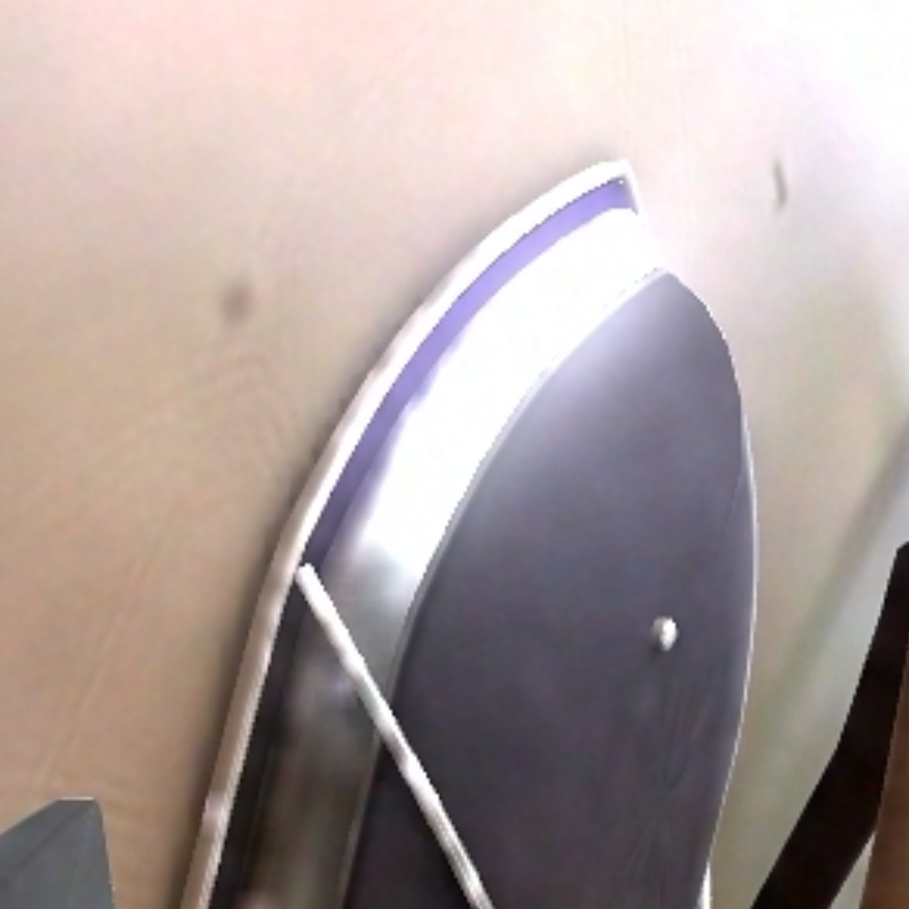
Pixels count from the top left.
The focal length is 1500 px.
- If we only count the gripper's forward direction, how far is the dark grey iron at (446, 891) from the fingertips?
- The dark grey iron at (446, 891) lies ahead of the gripper tips, along the gripper axis, by 5.0 inches.
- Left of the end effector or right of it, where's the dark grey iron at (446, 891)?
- Relative to my fingers, the dark grey iron at (446, 891) is on my left.
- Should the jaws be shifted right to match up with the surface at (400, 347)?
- No
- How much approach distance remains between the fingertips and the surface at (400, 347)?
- For the fingertips to be even with the surface at (400, 347), the arm must advance 7.4 inches.
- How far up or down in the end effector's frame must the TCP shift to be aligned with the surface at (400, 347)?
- The gripper's vertical error to the surface at (400, 347), expressed in its own frame, is 1.4 inches down.
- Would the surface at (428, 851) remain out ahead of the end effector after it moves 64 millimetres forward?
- Yes
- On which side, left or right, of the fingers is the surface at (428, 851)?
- From the hand's current position, the surface at (428, 851) is to the left.
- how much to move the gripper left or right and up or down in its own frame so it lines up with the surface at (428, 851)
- Aligning the claw with the surface at (428, 851) in the tool frame takes 1.3 inches to the left and 4.3 inches down.
